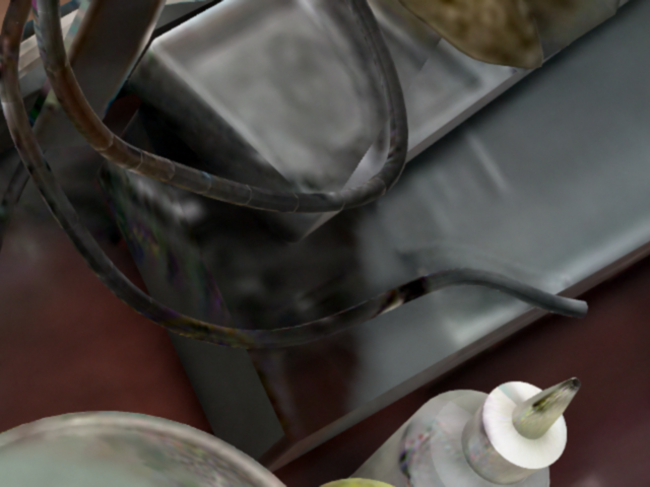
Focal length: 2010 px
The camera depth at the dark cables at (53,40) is 32 cm.
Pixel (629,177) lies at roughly 52 cm from the camera.
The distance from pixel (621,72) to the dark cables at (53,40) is 25 cm.
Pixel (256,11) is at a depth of 47 cm.
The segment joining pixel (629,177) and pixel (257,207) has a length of 14 cm.
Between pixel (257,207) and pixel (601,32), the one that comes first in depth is pixel (257,207).
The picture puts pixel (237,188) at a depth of 41 cm.
